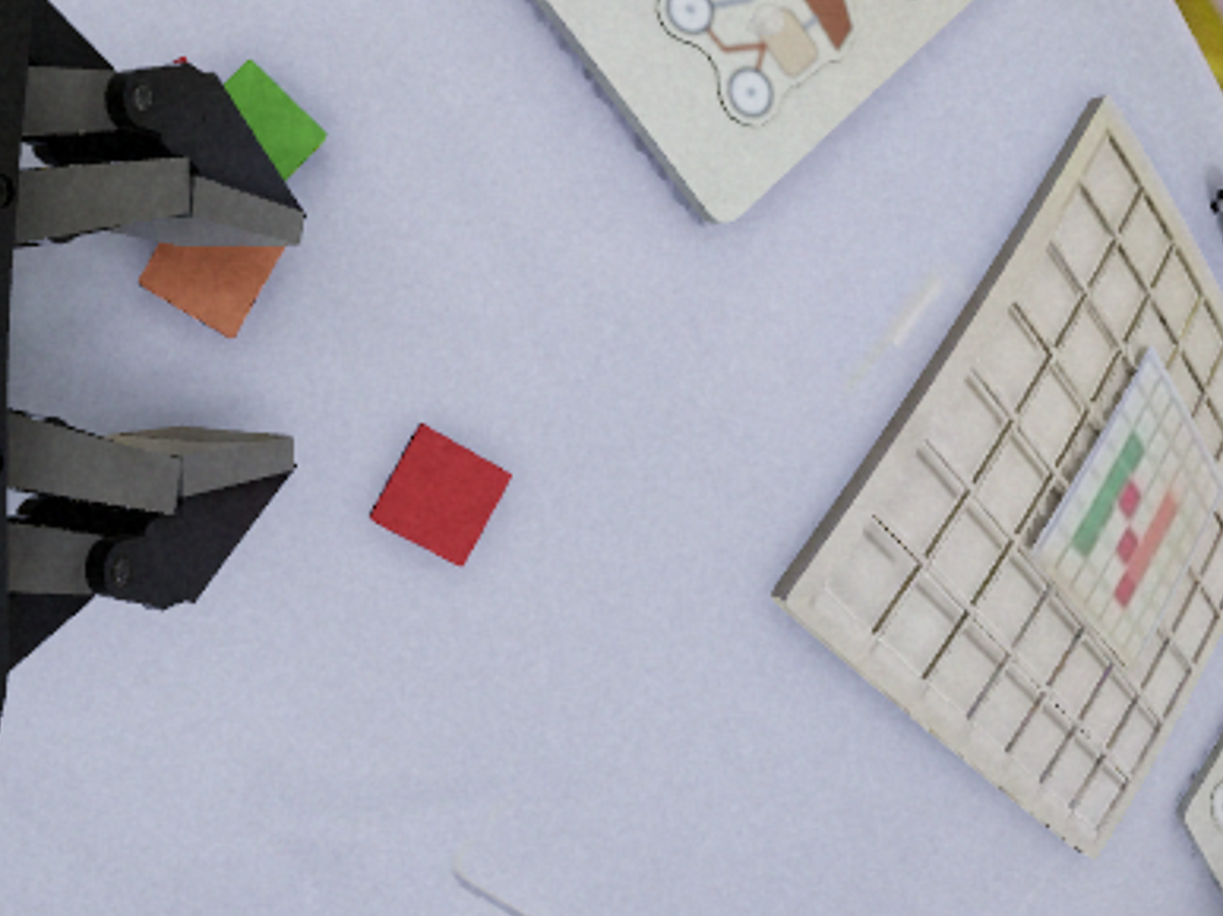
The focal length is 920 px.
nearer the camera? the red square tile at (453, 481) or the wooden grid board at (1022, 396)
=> red square tile
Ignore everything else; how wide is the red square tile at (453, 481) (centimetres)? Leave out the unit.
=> 2.5
